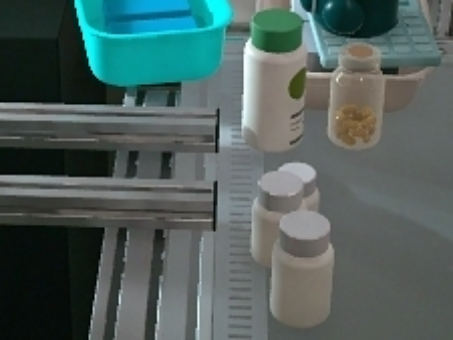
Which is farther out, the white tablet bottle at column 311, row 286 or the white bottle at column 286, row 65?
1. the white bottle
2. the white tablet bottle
1
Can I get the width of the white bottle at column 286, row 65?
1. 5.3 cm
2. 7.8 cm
1
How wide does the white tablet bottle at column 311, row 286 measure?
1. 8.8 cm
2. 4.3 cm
2
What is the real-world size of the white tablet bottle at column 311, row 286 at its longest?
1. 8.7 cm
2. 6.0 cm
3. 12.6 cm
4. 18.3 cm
1
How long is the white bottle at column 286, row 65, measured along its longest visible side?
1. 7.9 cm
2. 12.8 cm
2
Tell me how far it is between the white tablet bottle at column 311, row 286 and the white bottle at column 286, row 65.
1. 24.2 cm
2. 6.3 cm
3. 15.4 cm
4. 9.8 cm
1
